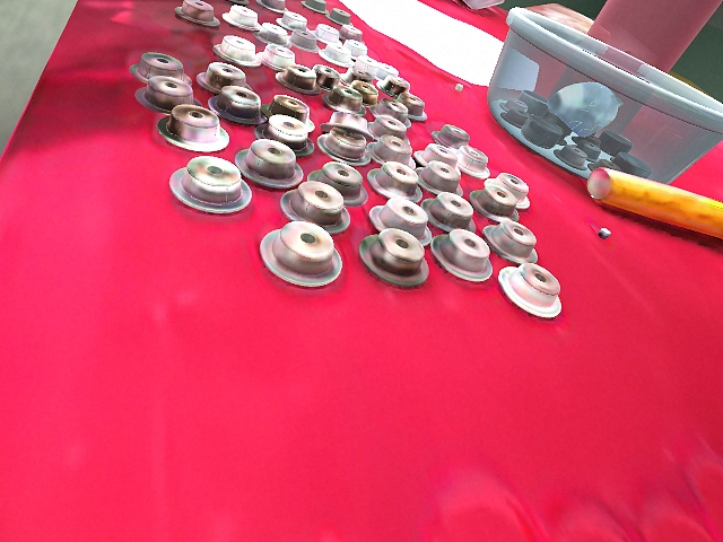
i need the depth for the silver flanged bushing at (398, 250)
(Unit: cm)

18.9 centimeters

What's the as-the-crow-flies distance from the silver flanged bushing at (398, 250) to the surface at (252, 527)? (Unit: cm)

11.7 centimeters

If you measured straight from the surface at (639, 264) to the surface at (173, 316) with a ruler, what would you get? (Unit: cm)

29.0 centimeters

